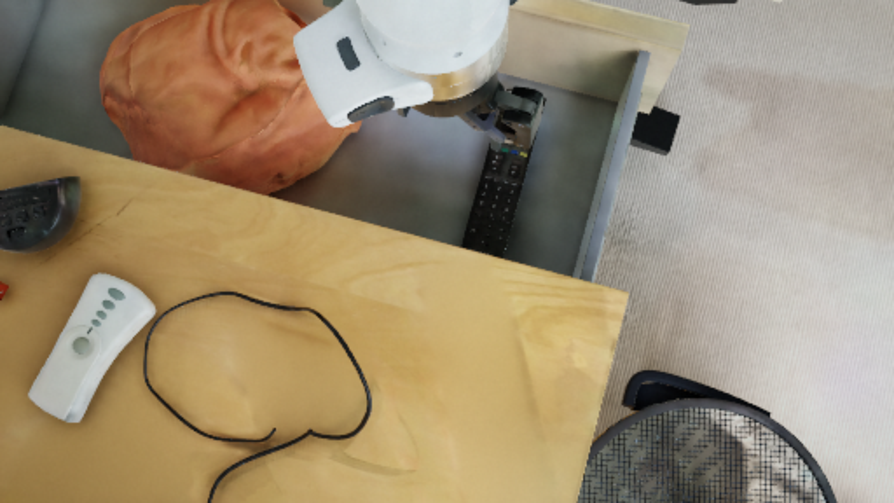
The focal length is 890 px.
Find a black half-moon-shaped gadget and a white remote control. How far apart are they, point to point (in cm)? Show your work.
Black half-moon-shaped gadget: at (27, 215), depth ≈ 78.5 cm
White remote control: at (65, 392), depth ≈ 76.8 cm
Gap in the image plane ≈ 15.8 cm
Depth gap = 78.5 - 76.8 = 1.7 cm
Total distance = √(gap in the image plane² + depth gap²) = √(15.8² + 1.7²) = 15.9 cm
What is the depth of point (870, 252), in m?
1.52
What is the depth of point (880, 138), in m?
1.55
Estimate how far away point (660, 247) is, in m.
1.54
